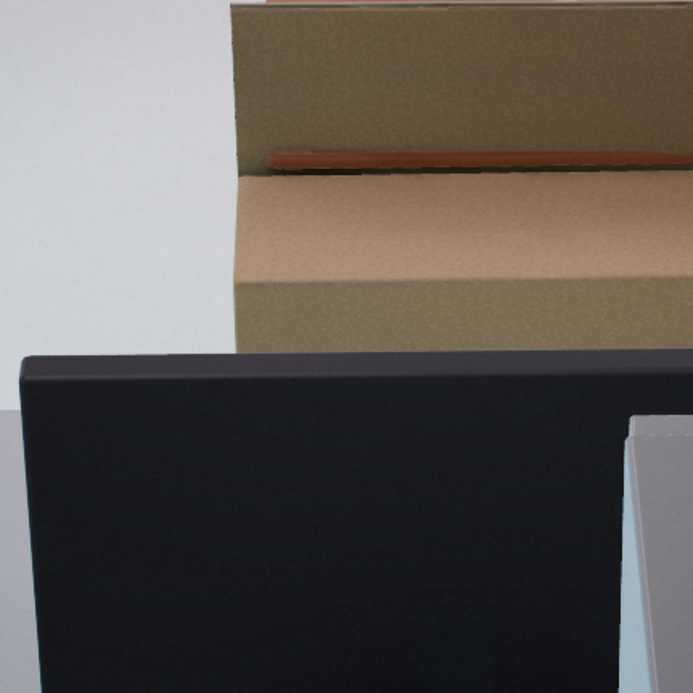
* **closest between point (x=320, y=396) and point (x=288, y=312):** point (x=320, y=396)
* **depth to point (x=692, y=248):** 3.80 meters
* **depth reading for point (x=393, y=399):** 2.75 meters
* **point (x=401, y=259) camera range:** 3.79 meters
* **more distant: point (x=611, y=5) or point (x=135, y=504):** point (x=611, y=5)
